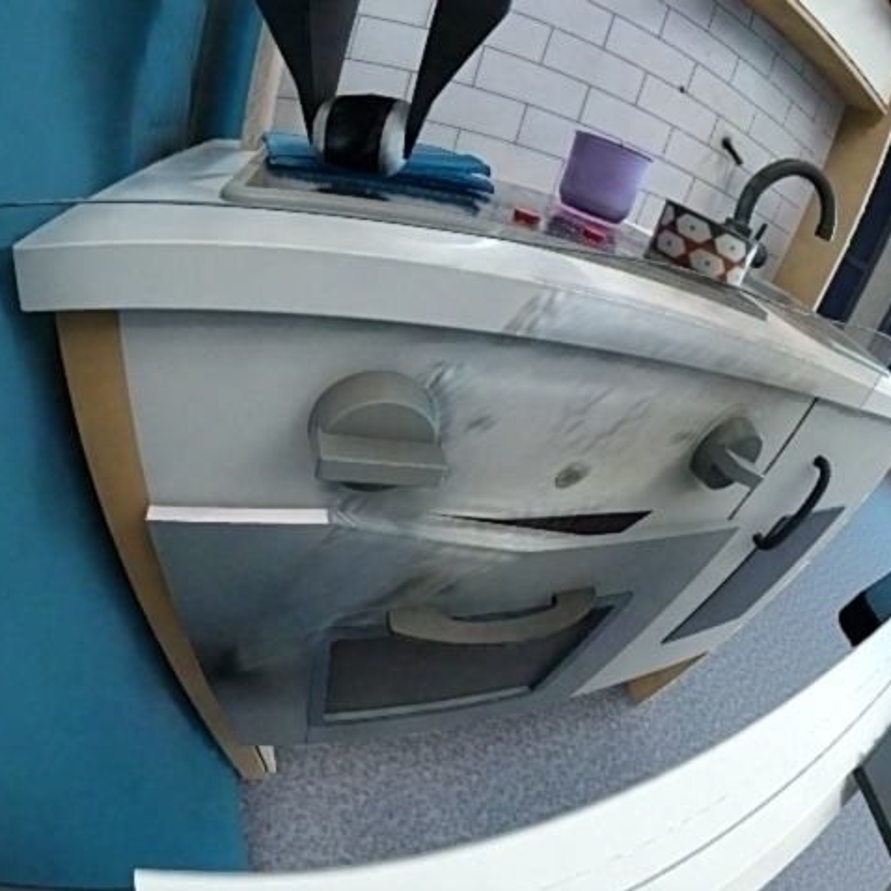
Of the purple cup @ (606, 185) and the oven knob @ (355, 446), the one nearer the lens is the oven knob.
